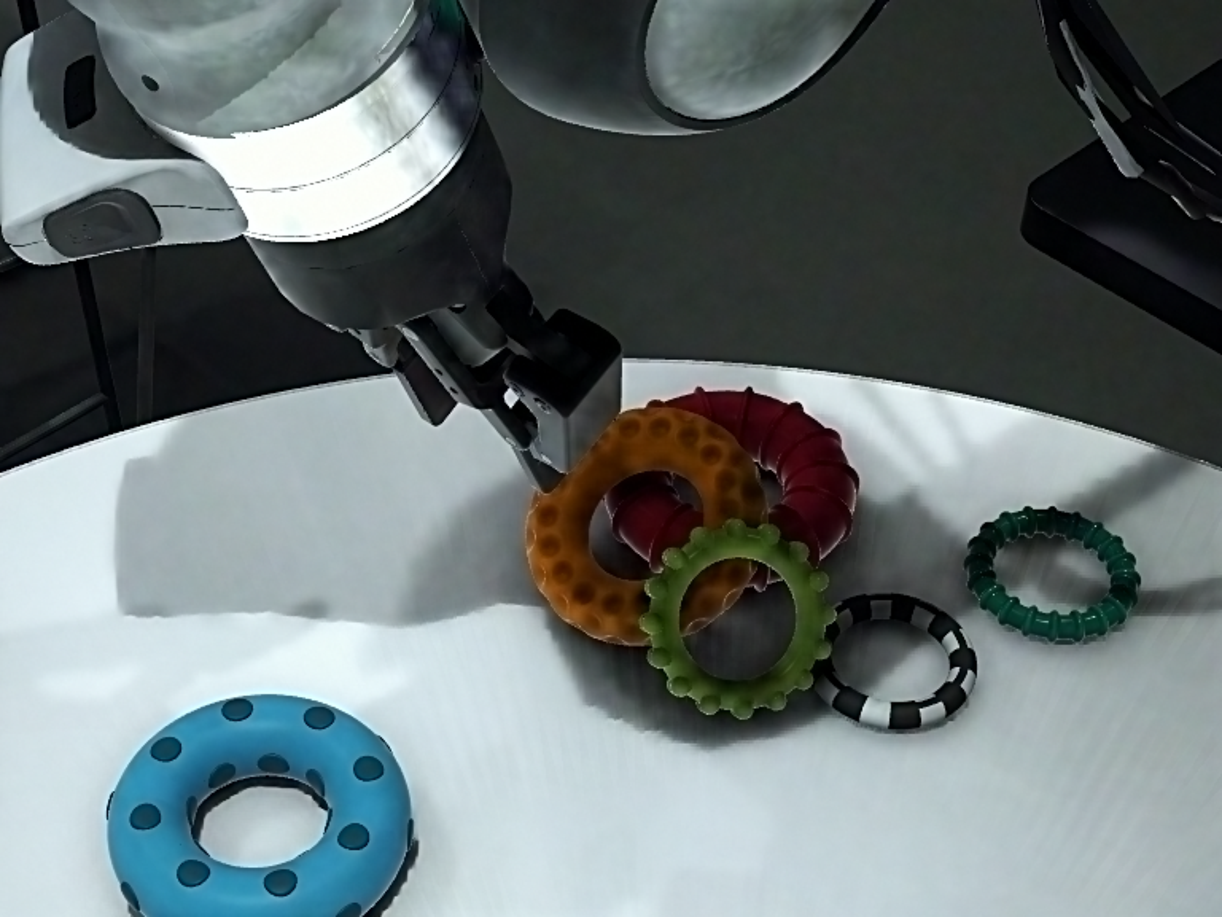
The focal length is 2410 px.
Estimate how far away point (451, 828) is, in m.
0.79
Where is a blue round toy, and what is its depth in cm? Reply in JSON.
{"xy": [161, 849], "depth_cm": 74.9}
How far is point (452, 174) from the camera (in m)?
0.65
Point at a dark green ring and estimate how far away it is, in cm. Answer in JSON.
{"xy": [1103, 620], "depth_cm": 85.8}
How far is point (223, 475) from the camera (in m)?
0.91
